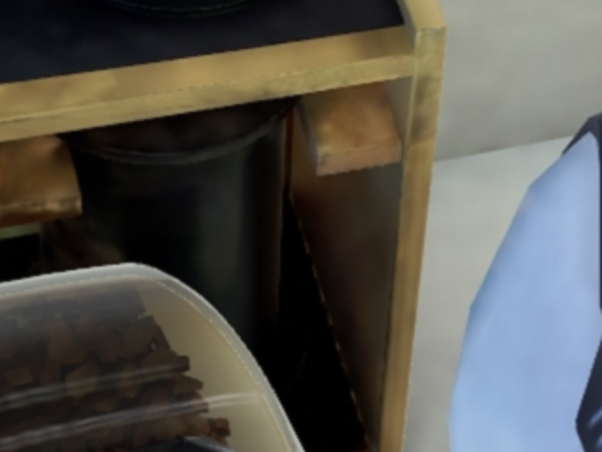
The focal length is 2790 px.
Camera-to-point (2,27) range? around 28.4 inches
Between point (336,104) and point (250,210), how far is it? around 1.8 inches
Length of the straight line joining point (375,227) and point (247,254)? around 1.5 inches
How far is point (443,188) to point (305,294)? around 3.0 inches
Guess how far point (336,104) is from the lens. around 29.8 inches
